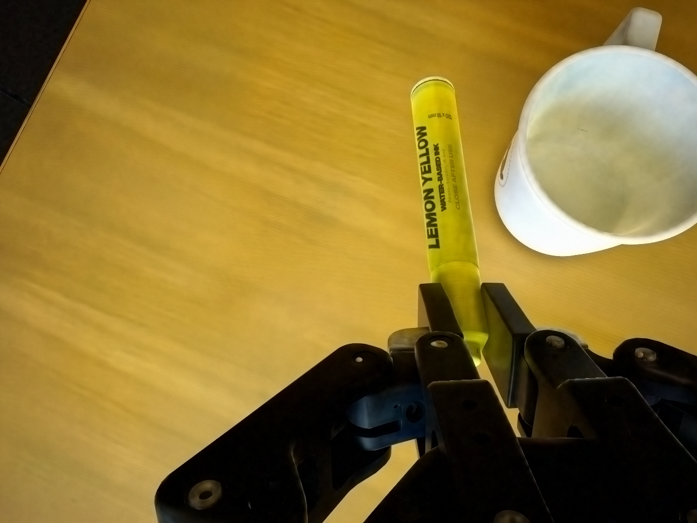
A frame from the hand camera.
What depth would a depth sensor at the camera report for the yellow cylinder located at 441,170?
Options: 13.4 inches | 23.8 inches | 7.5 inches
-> 7.5 inches
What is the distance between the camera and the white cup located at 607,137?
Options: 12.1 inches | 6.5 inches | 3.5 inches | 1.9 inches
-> 12.1 inches
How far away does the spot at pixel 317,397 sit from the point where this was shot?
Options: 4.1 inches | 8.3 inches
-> 4.1 inches
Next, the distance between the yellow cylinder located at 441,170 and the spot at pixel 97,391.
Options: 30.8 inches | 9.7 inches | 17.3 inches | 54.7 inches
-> 9.7 inches
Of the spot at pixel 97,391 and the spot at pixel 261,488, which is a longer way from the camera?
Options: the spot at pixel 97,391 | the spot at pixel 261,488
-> the spot at pixel 97,391
